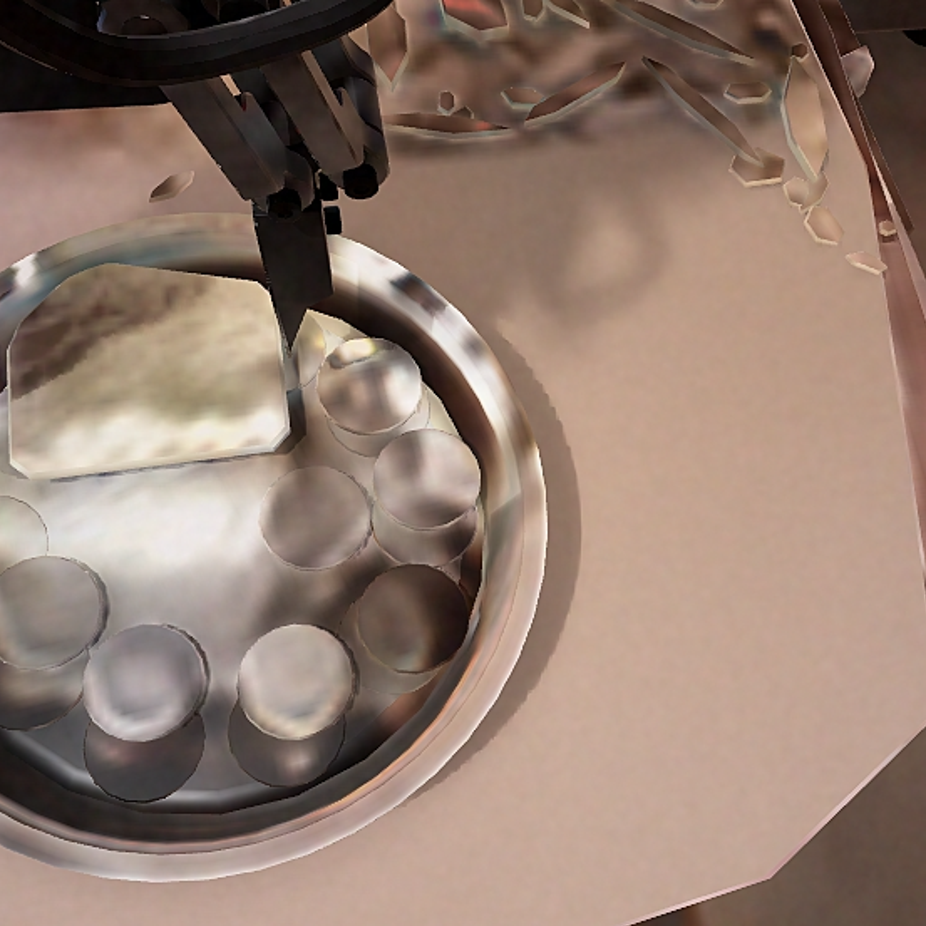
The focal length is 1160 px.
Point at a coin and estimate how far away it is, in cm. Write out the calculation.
Pixel: (313, 518)
Opposite edges: (257, 518), (370, 518)
Apparent span = 370 - 257 = 113 px
Real span ~ 2.5 cm
Depth = focal length * real span / apparent span = 1160 * 2.5 / 113 = 25.7 cm
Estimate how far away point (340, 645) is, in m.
0.25
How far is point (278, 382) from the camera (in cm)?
26.4
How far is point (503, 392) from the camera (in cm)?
26.6
